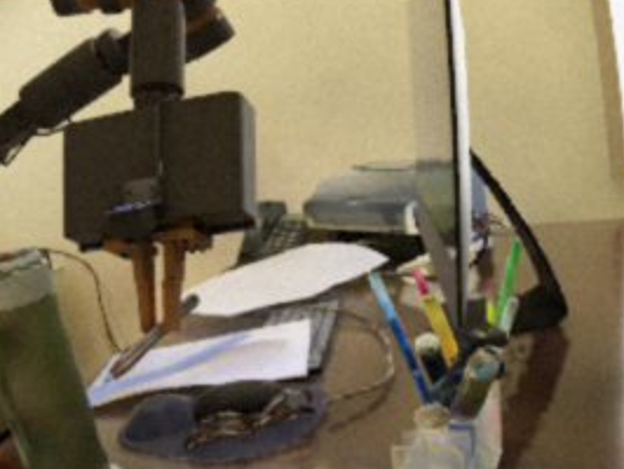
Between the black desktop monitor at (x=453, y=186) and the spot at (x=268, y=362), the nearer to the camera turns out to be the black desktop monitor at (x=453, y=186).
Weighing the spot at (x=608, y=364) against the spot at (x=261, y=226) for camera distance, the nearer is the spot at (x=608, y=364).
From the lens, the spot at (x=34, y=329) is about 23.0 inches away.
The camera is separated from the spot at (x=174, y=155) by 19.6 inches.
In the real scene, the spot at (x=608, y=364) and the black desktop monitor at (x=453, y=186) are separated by 10.9 inches, point to point.
